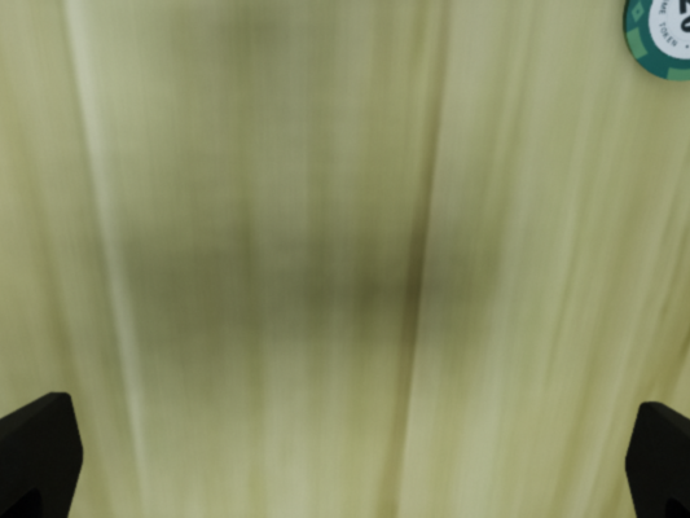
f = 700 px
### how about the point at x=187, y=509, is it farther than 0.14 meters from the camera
Yes.

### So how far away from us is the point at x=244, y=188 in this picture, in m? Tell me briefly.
It's 0.23 meters away.

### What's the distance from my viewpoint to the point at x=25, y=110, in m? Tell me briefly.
About 0.22 meters from the camera.

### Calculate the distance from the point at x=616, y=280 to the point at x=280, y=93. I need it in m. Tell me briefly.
roughly 0.13 meters

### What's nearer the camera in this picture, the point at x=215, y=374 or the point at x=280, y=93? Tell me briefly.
The point at x=280, y=93 is closer.

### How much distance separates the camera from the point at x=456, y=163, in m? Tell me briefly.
About 0.23 meters from the camera.

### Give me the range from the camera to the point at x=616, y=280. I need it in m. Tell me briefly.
I'd estimate 0.25 meters.

